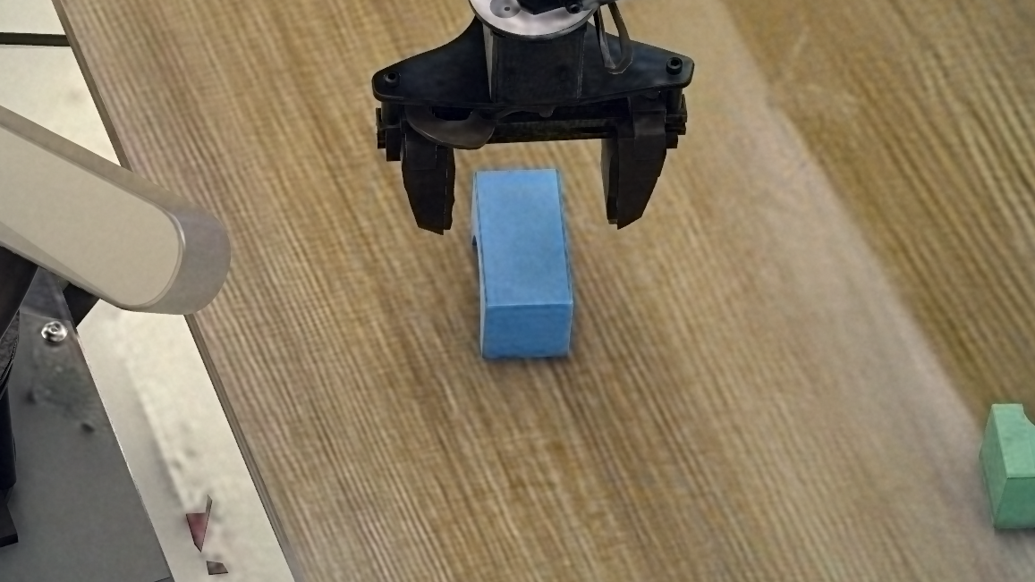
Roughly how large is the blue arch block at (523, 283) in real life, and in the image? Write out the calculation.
Real size ~ 6.6 cm
Opposite edges: (514, 170), (529, 357)
Apparent size = sqrt((529 - 514)**2 + (357 - 170)**2) = 188 px
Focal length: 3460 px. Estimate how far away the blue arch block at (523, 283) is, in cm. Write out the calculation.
Depth = focal length * real size / apparent size = 3460 * 6.6 / 188 = 121.5 cm
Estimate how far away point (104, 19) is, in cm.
127.2
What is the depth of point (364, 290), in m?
1.198
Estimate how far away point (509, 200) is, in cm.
118.5
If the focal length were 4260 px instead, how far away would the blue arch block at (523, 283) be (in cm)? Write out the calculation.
Depth = focal length * real size / apparent size = 4260 * 6.6 / 188 = 149.6 cm
